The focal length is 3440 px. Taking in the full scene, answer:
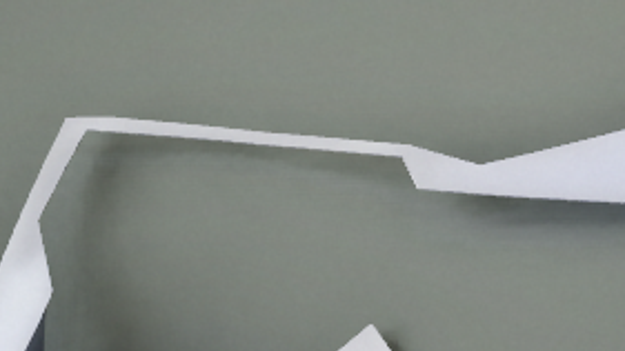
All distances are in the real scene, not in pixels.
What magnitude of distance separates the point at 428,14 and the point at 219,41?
23 mm

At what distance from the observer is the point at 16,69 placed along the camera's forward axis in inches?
14.82

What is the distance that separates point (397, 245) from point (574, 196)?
2.0 centimetres

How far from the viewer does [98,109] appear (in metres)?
0.373

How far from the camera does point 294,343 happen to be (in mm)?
358

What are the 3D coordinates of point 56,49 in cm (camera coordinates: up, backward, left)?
(1.4, -37.7, 2.8)

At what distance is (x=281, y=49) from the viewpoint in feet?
1.236

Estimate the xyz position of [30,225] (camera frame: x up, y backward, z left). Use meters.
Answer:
(-0.005, -0.359, 0.029)

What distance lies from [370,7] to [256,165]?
24 millimetres

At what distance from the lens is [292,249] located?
364 mm

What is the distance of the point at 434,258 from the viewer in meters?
0.363

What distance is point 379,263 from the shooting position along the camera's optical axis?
0.363m

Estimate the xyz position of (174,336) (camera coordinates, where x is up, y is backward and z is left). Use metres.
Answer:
(-0.017, -0.359, 0.014)

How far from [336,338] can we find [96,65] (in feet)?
0.141

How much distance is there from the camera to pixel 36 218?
360 millimetres

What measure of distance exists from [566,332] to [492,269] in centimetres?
1.1

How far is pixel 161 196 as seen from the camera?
36.8 cm
